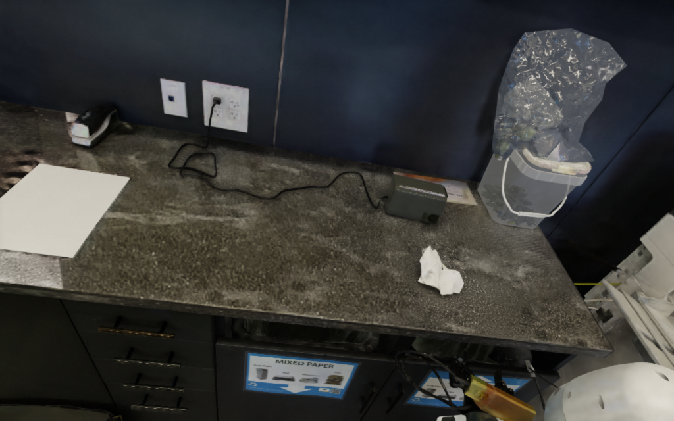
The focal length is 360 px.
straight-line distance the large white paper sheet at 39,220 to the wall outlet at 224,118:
55.4 cm
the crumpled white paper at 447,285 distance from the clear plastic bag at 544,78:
61.0 cm
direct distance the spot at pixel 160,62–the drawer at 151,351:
78.6 cm
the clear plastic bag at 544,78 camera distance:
96.5 cm
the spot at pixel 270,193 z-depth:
103.8 cm
